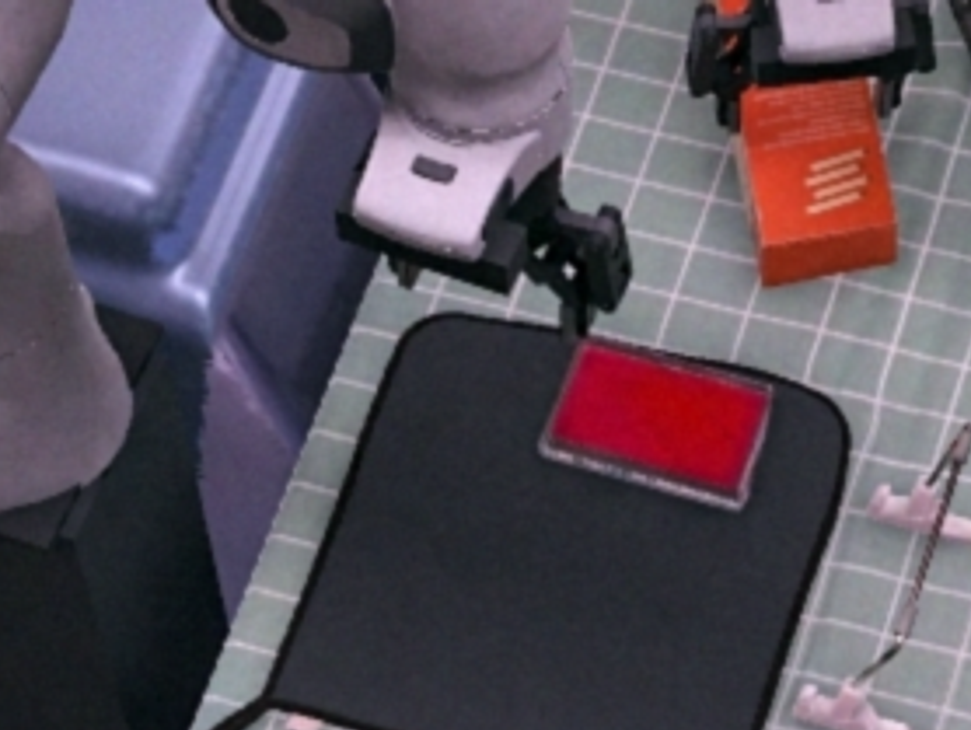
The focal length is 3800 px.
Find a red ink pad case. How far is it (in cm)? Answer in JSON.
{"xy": [682, 434], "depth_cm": 227.5}
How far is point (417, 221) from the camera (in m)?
1.790
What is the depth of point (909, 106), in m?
2.396
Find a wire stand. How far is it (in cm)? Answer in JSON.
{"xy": [892, 508], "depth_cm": 224.8}
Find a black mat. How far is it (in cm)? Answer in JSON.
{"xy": [515, 658], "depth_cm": 222.2}
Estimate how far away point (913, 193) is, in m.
2.364
